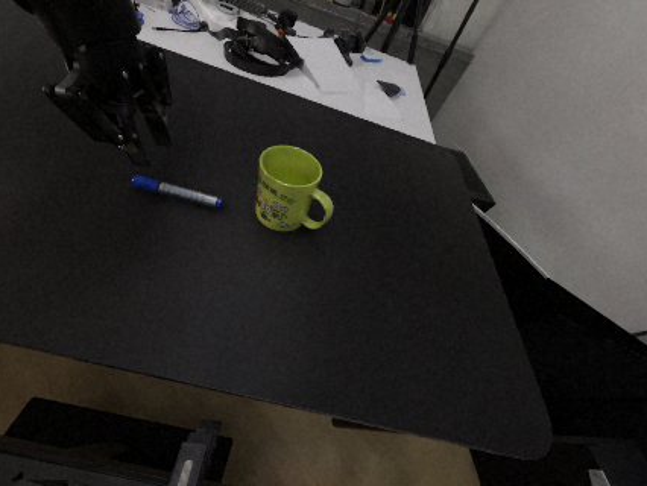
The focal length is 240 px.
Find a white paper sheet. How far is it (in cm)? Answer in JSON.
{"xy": [340, 76], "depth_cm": 84.3}
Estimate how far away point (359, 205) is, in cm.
45.9
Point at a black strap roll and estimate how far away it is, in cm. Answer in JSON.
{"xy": [239, 50], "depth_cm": 72.1}
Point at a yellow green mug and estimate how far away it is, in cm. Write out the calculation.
Position in the image: (286, 202)
Edges: (293, 147), (293, 229)
Size in pixels = 229 − 147 = 82 px
Physical size ≈ 12.0 cm
Distance = focal length × physical size / size in pixels = 240 × 12.0 / 82 = 35.1 cm
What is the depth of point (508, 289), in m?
0.94
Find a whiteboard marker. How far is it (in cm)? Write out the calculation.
Position in the image: (161, 186)
Edges: (156, 186), (222, 204)
Size in pixels = √((222 − 156)² + (204 − 186)²) = 68 px
Physical size ≈ 9.6 cm
Distance = focal length × physical size / size in pixels = 240 × 9.6 / 68 = 33.9 cm
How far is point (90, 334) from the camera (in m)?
0.24
